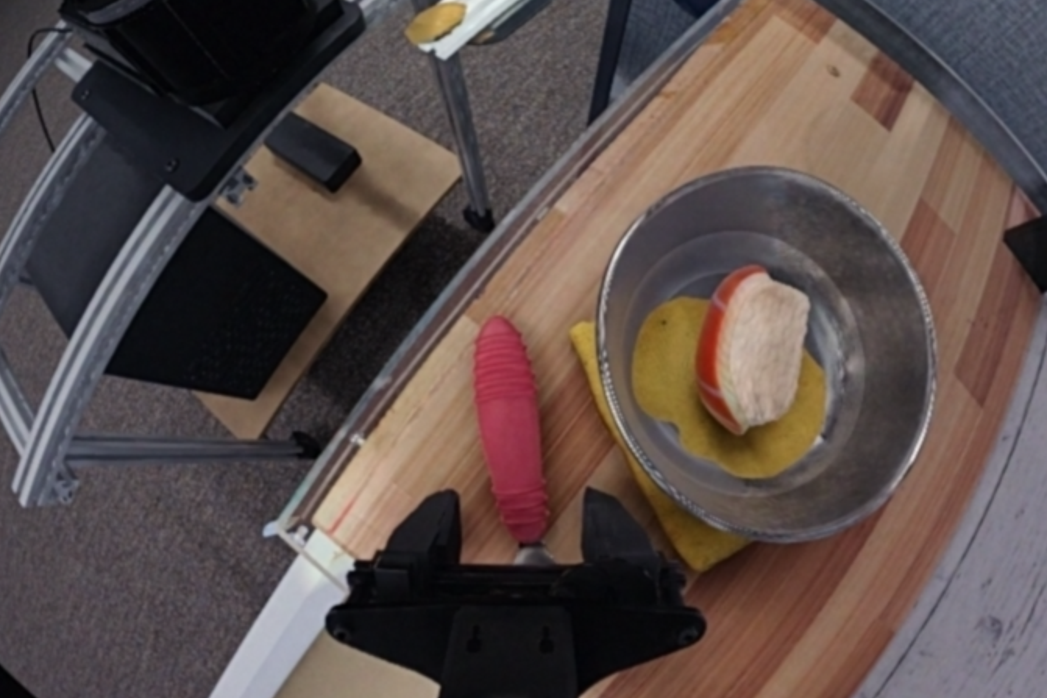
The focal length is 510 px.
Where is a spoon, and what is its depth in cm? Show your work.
Position in the image: (509, 373)
Edges: (482, 444), (539, 437)
Span in pixels = √((539 - 482)² + (444 - 437)²) = 57 px
Physical span ≈ 2.0 cm
Distance from the camera = focal length × physical span / span in pixels = 510 × 2.0 / 57 = 17.9 cm
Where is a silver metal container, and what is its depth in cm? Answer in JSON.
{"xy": [846, 281], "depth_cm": 16.4}
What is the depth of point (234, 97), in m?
0.179
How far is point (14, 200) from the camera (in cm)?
77.3
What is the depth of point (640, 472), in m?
0.181
